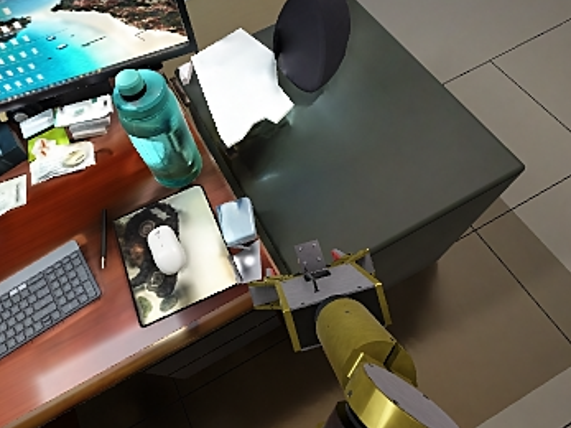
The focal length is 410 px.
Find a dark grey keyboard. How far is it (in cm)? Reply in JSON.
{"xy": [30, 308], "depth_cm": 79.9}
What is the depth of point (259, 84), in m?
1.011
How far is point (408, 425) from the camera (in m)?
0.194
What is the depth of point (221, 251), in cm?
82.2
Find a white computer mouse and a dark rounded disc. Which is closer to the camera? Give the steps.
White computer mouse: pixel (168, 264), depth ~ 79.4 cm
Dark rounded disc: pixel (297, 46), depth ~ 101.6 cm
Depths: 79.4 < 101.6
Answer: white computer mouse
